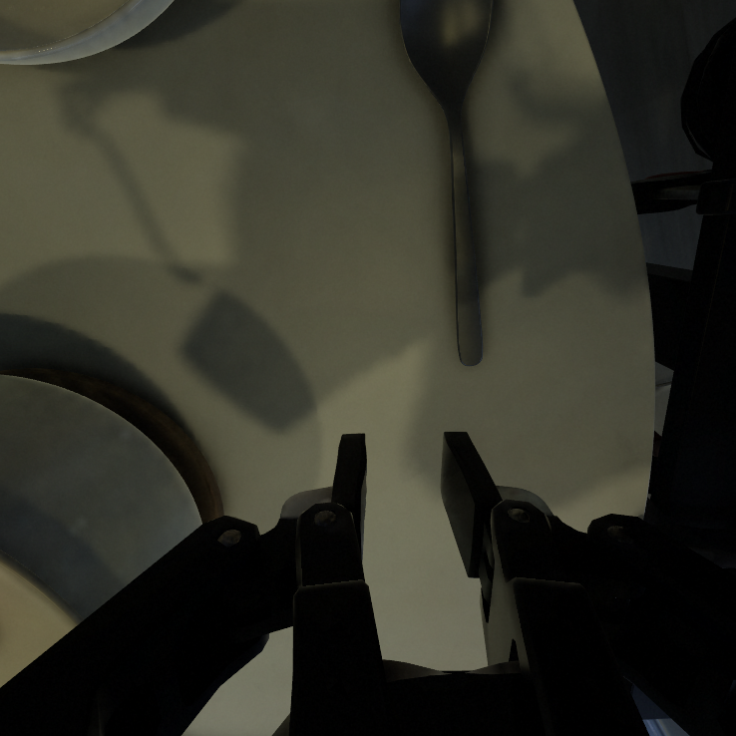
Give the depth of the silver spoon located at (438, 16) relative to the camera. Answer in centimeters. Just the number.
19.1
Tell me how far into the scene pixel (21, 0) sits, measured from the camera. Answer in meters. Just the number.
0.177
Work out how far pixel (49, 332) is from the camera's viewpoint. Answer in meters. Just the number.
0.238
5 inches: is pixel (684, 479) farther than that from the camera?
yes
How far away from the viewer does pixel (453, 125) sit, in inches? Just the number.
7.8
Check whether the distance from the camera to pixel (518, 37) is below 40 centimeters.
yes
